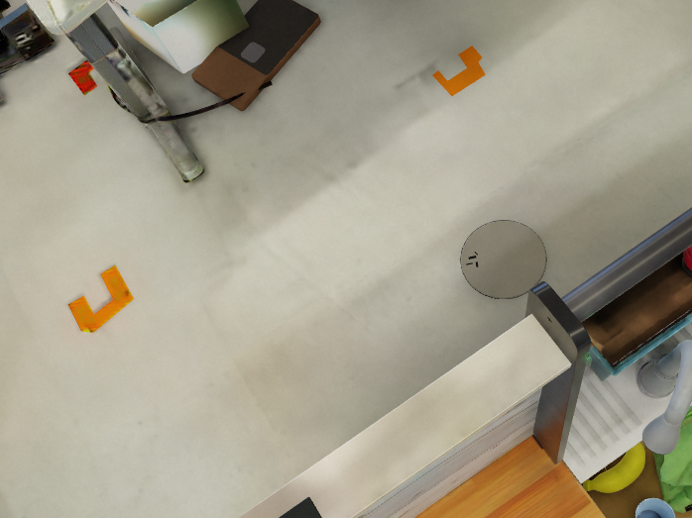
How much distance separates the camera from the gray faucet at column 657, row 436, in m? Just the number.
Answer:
0.77
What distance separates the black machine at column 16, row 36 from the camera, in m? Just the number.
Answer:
2.09
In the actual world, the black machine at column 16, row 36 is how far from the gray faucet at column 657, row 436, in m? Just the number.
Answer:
1.99
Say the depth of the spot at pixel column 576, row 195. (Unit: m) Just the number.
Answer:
1.67
